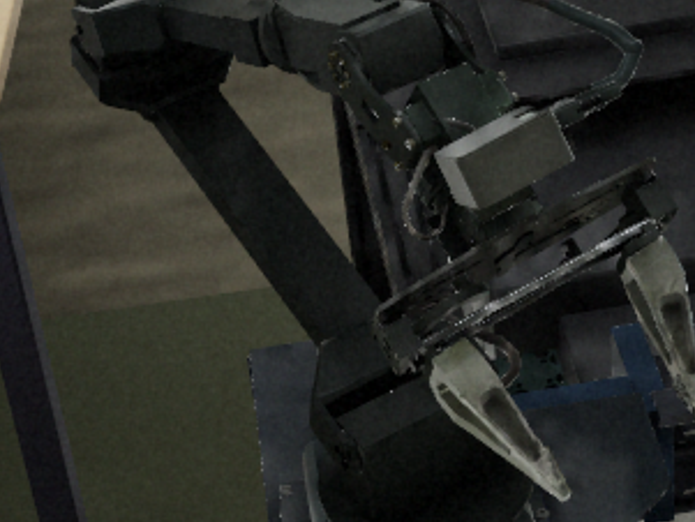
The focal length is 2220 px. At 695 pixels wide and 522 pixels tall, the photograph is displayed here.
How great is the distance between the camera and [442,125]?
1.022m

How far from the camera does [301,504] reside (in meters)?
1.357

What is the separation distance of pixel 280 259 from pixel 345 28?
0.820 ft

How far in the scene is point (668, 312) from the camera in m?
1.025

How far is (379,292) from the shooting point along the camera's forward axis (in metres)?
2.066

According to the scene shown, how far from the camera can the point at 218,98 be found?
135.5 centimetres

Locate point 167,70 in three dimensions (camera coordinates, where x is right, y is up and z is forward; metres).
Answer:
(-0.110, 0.116, 1.356)

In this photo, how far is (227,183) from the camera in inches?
51.78

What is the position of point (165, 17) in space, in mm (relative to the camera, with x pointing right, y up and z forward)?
(-104, 139, 1269)

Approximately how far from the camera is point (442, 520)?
1231 millimetres

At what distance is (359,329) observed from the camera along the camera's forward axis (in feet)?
4.096

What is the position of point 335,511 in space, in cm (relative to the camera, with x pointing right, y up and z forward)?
(-0.6, -14.1, 124.5)

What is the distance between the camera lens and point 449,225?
1.063m

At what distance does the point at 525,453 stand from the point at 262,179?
1.191 feet
